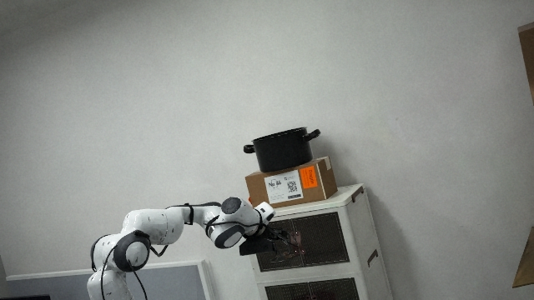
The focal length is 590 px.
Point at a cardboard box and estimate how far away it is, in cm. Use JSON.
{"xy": [284, 188], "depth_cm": 237.9}
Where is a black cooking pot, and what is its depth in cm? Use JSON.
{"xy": [278, 156], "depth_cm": 233.1}
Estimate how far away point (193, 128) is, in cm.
286.2
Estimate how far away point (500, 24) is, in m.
2.134
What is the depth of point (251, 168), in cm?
274.9
